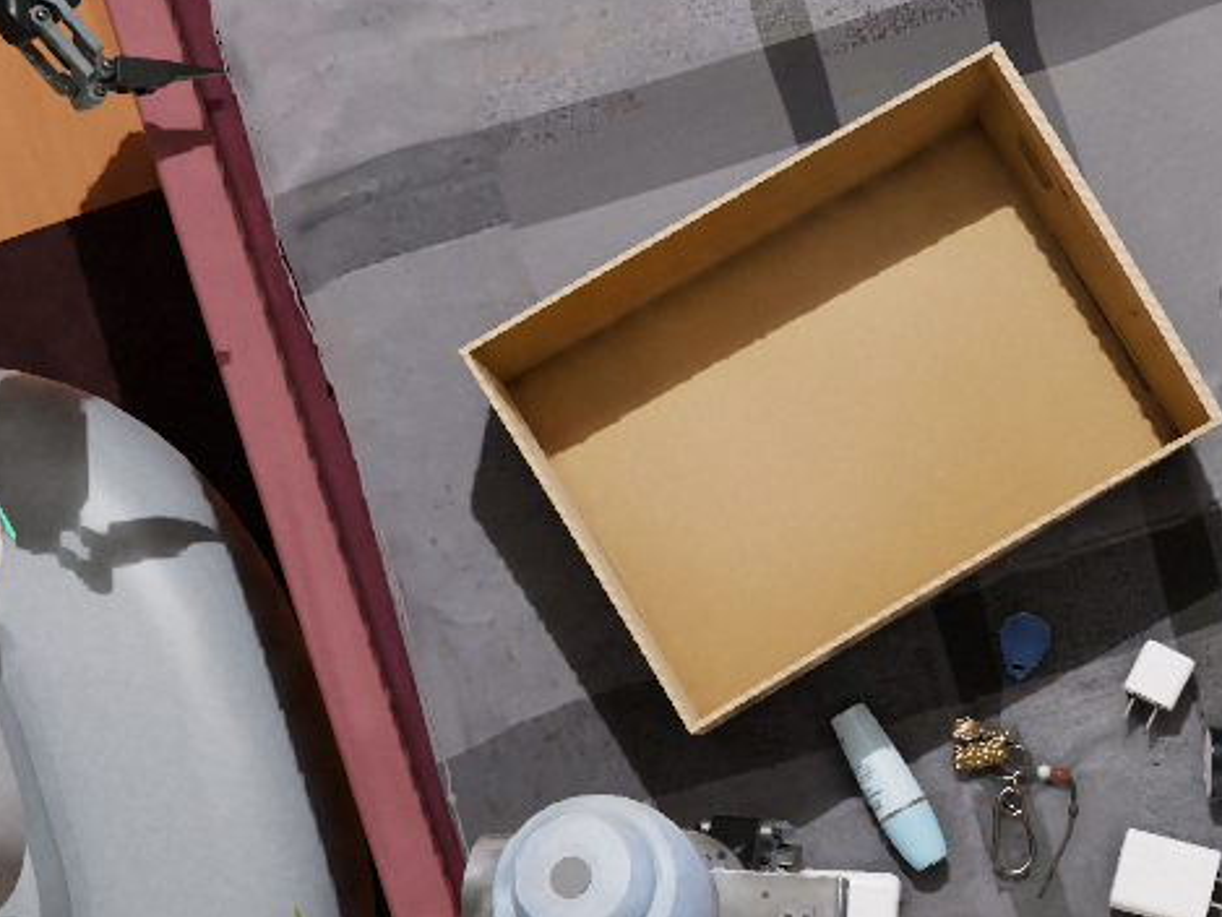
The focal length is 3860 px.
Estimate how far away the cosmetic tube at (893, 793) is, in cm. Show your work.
Physical size ≈ 8.8 cm
Opposite edges: (846, 711), (932, 862)
Apparent size = sqrt((932 - 846)^2 + (862 - 711)^2) = 174 px
Distance from the camera = focal length * physical size / apparent size = 3860 * 8.8 / 174 = 195.2 cm
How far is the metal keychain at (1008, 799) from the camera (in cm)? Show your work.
Physical size ≈ 7.6 cm
Opposite edges: (976, 722), (1034, 859)
Apparent size = sqrt((1034 - 976)^2 + (859 - 722)^2) = 149 px
Distance from the camera = focal length * physical size / apparent size = 3860 * 7.6 / 149 = 196.9 cm
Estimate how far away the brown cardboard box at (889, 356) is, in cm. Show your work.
Physical size ≈ 32.3 cm
Opposite edges: (578, 543), (1111, 224)
Apparent size = sqrt((1111 - 578)^2 + (543 - 224)^2) = 621 px
Distance from the camera = focal length * physical size / apparent size = 3860 * 32.3 / 621 = 200.8 cm
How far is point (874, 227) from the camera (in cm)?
200.9
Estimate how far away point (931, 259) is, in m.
2.00
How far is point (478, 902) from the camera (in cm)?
169.0
